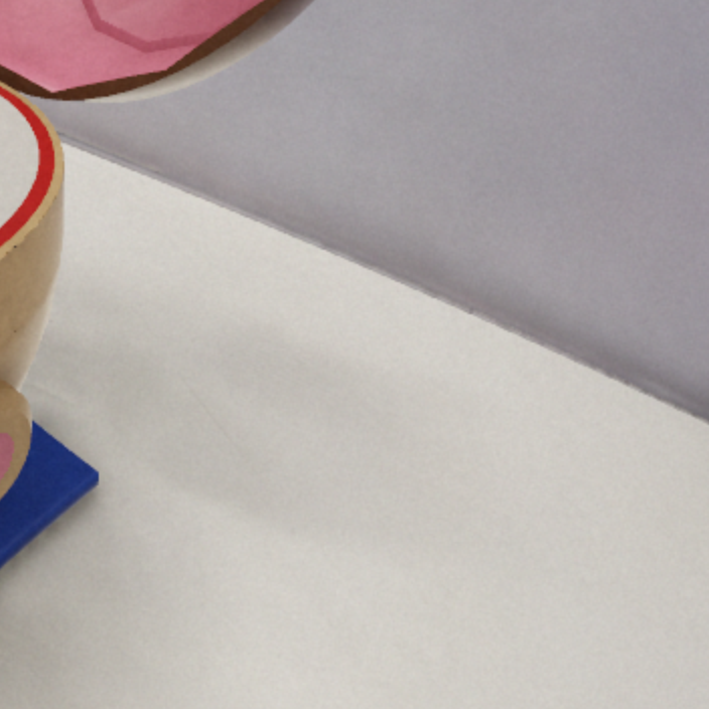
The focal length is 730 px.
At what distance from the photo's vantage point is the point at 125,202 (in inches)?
19.38

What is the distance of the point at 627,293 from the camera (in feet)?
1.674

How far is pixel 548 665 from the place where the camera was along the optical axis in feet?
0.993

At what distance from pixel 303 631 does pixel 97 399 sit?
5.93 inches

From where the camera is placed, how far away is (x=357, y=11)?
45.8 cm

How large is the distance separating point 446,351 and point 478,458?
3.76 inches

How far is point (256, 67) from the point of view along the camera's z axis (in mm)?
496

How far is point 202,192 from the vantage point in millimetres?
556

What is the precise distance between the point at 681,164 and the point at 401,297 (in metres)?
0.215

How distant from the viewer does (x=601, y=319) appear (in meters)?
0.527

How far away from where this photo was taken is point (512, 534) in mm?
363

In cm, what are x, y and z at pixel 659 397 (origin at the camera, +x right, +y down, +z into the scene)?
(24.1, 3.3, 54.5)

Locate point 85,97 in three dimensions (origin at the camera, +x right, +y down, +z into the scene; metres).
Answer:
(-0.092, -0.086, 0.228)

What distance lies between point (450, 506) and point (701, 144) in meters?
0.295

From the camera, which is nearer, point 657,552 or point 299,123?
point 657,552

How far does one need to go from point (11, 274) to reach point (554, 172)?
0.395 metres

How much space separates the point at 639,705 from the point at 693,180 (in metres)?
0.341

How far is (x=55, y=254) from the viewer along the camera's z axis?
20.2 centimetres

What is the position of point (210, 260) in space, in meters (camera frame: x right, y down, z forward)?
(-0.094, -0.061, 0.469)
